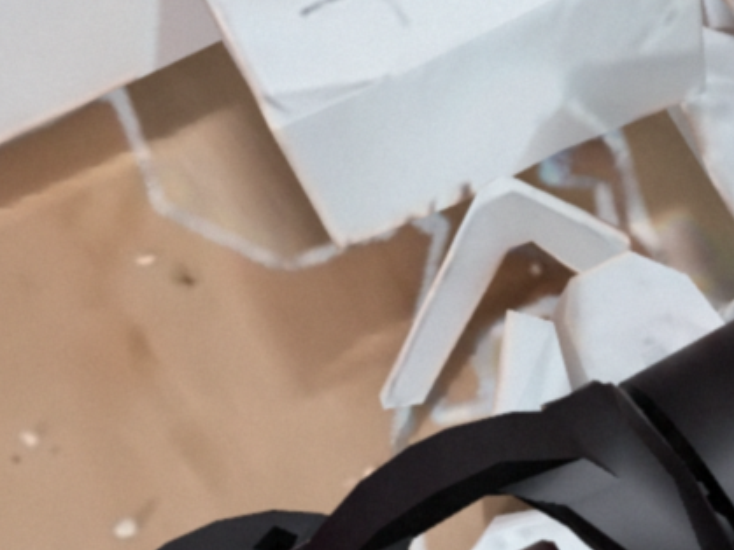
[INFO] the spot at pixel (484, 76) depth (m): 0.26
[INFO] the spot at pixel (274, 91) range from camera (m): 0.26
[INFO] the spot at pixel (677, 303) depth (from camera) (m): 0.26
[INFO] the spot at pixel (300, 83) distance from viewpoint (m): 0.26
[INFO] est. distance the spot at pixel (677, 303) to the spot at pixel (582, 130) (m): 0.05
